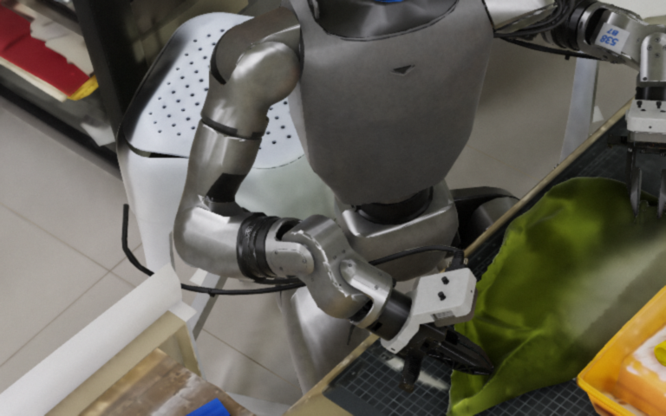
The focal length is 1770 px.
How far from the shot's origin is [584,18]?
1.934 m

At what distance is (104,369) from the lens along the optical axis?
6.115ft

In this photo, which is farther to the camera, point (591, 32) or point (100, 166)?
point (100, 166)

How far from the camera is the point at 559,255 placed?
1.883m

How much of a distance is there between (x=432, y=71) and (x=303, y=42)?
13.7cm

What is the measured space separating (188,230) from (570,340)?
40.7 centimetres

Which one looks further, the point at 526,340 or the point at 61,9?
the point at 61,9

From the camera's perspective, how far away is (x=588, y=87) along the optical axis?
107.08 inches

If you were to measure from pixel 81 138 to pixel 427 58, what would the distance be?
61.05 inches

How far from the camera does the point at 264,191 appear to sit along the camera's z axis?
231.3cm

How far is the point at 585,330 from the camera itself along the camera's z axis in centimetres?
182.2

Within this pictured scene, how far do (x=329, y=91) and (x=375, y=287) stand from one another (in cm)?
21.2

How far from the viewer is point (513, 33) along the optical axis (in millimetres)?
1925

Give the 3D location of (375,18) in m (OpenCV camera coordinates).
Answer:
(0.043, -0.188, 1.753)

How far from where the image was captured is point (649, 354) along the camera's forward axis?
69.59 inches

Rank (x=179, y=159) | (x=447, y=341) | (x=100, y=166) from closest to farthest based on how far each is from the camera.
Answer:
(x=447, y=341) → (x=179, y=159) → (x=100, y=166)

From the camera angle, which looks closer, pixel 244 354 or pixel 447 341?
pixel 447 341

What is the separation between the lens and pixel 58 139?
3275mm

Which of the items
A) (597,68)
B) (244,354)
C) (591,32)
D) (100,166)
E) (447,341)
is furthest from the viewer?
(100,166)

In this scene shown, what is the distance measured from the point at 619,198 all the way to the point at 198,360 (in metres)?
0.503

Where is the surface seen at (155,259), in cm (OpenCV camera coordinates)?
(-25.1, 7.3, 249.8)

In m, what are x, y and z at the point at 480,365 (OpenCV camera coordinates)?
(0.147, 0.157, 1.761)

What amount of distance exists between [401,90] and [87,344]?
0.420 meters
